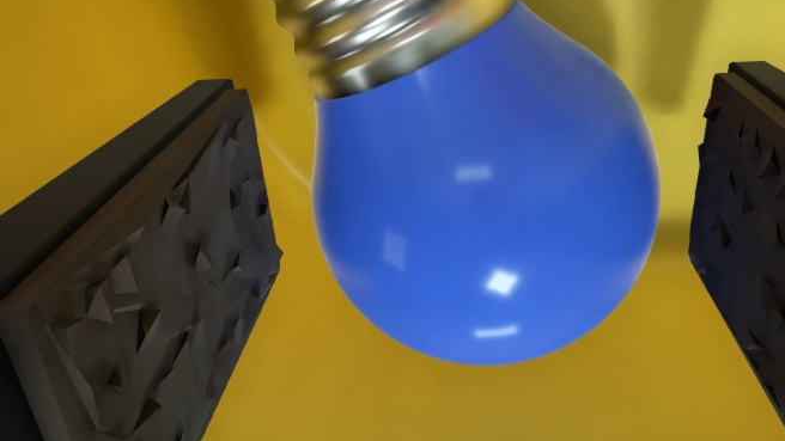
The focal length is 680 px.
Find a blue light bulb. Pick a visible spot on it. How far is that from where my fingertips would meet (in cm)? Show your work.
Where the fingertips would meet: at (480, 176), depth ≈ 8.4 cm
Blue light bulb: at (505, 238), depth ≈ 6.6 cm
Ahead = object depth − fingertip depth = 6.6 − 8.4 = -1.8 cm
Right of the fingertips ≈ 0.2 cm
Down from the fingertips ≈ 0.7 cm
Distance = √(ahead² + right² + down²) = √((-1.8)² + 0.2² + 0.7²) = 1.9 cm
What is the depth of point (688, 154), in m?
0.109
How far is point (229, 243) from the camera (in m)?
0.071
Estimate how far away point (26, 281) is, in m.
0.042
